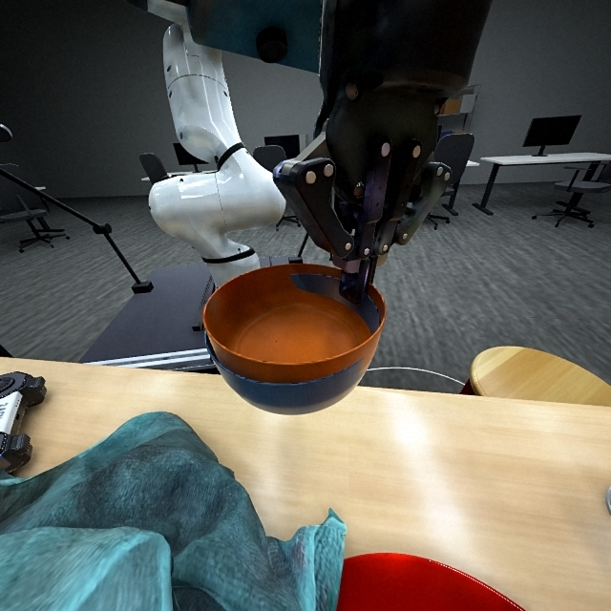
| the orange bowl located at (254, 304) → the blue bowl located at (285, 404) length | 4 inches |
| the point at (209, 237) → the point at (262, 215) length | 4 inches |
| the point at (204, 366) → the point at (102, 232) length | 24 inches |
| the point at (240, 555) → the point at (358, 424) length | 6 inches |
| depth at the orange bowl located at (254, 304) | 9 inches |
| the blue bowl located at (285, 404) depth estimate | 5 inches |
